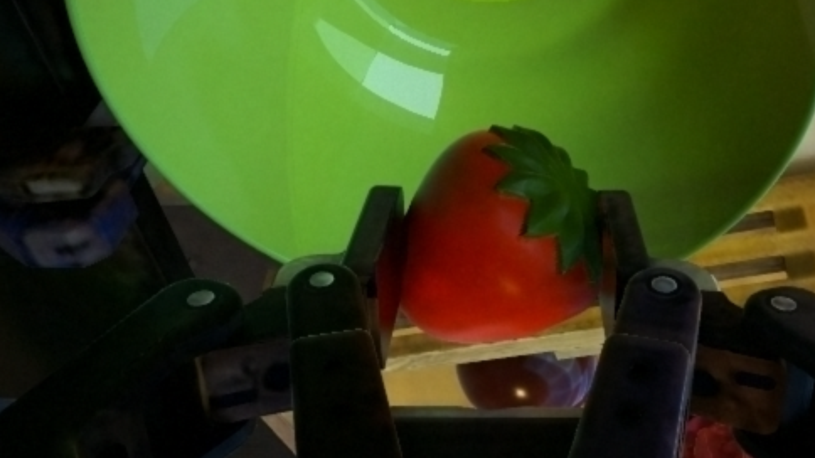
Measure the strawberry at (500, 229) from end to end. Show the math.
True span ≈ 4.4 cm
Edges: (500, 126), (500, 341)
Apparent span = 341 - 126 = 215 px
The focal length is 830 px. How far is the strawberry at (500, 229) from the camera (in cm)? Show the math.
Depth = focal length · true span / apparent span = 830 · 4.4 / 215 = 17.0 cm
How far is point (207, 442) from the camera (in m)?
0.134
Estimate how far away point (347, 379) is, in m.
0.107
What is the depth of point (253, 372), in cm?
13.4
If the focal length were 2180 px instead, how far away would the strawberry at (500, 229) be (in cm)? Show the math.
Depth = focal length · true span / apparent span = 2180 · 4.4 / 215 = 44.6 cm
